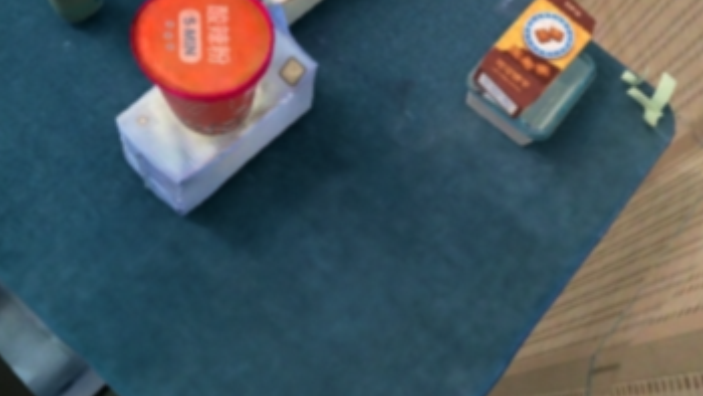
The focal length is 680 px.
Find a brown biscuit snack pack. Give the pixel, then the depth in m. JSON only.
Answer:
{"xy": [519, 83], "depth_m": 0.752}

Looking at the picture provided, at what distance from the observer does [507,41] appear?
769 mm

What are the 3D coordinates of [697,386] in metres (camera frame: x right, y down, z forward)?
(0.350, 0.190, 0.688)

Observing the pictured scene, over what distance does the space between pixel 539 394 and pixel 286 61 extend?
2.240 ft

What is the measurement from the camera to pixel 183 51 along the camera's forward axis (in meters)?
0.580

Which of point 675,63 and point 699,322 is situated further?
point 675,63

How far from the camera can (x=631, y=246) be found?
3.638 feet

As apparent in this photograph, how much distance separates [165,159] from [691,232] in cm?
69.5

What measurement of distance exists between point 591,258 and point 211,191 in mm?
807

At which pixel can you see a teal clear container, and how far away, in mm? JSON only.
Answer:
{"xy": [521, 137], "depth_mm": 801}

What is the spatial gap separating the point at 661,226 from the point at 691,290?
29.0 cm

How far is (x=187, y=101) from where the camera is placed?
594 millimetres

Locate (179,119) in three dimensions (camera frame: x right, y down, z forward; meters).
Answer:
(-0.169, -0.077, 0.669)

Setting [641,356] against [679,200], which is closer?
[641,356]

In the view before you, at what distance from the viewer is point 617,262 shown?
43.86 inches

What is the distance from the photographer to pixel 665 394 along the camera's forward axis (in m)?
0.742

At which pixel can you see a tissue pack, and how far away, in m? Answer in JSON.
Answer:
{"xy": [191, 163], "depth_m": 0.668}

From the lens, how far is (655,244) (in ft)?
3.319

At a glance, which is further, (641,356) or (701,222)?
(701,222)

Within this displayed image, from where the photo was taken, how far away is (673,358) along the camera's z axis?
2.365 feet
